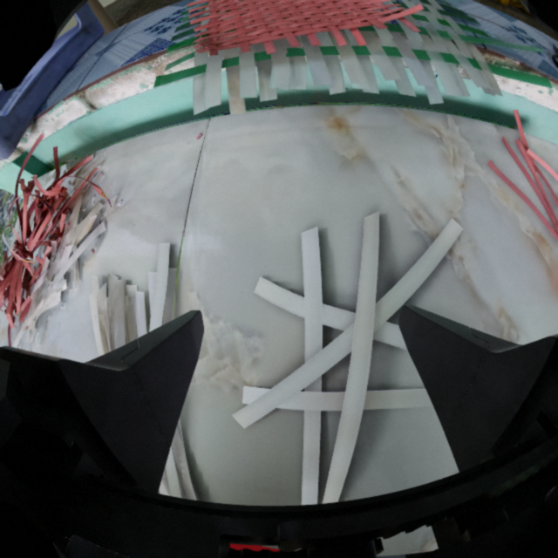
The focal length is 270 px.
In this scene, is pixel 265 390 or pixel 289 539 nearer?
pixel 289 539

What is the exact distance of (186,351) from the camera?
8.9 centimetres

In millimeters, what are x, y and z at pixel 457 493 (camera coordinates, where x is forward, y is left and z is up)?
(24, -26, -31)

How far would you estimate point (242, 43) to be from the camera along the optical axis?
0.202 meters

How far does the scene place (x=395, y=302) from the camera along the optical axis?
0.241m

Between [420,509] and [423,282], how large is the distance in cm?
25.4

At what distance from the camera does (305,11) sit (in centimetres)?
20.3

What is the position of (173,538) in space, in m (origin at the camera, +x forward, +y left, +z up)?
(0.027, 0.018, -0.044)

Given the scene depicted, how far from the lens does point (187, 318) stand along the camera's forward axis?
3.77 inches

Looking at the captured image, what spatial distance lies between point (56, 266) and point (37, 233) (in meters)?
0.081

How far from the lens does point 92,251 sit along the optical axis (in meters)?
0.346

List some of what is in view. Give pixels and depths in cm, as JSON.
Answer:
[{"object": "pink woven panel", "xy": [259, 35], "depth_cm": 20.4}]

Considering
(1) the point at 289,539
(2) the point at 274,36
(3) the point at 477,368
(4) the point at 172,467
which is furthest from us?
(4) the point at 172,467

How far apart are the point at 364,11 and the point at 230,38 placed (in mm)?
161

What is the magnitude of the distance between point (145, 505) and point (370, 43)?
0.358 m

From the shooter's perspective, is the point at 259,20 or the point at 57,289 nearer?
the point at 259,20

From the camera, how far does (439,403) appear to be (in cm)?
7.7

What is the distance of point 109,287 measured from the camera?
32.0 cm
